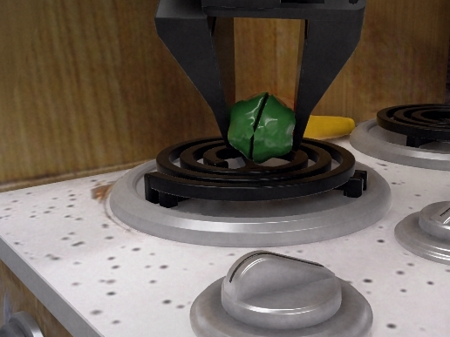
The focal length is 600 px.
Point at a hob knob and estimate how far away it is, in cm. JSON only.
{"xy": [248, 291], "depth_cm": 17.5}
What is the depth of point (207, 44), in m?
0.235
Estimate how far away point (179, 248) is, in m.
0.239
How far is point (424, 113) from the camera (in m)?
0.418
